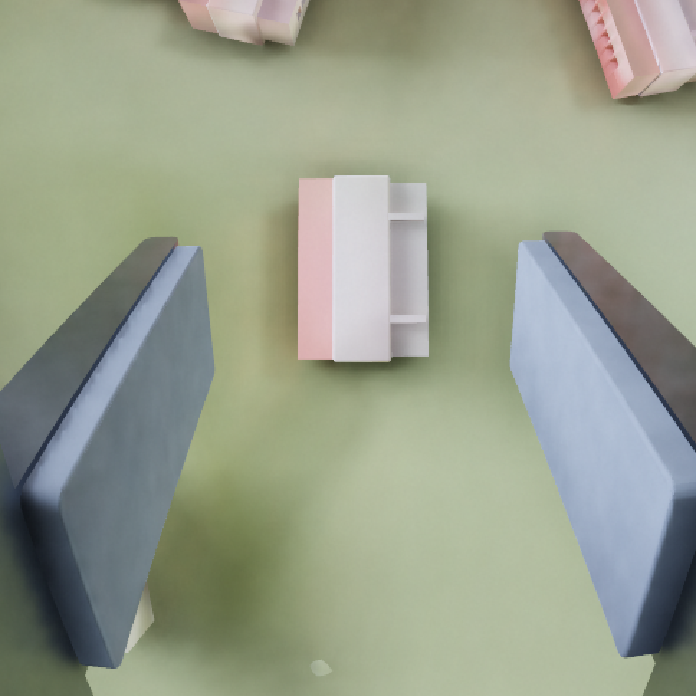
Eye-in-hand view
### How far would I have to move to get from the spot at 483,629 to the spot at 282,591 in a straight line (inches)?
1.5 in

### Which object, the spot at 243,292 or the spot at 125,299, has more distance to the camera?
The spot at 243,292

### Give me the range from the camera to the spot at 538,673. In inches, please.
5.1 in

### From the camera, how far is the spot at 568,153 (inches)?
5.1 in

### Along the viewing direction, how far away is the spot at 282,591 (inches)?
5.2 in

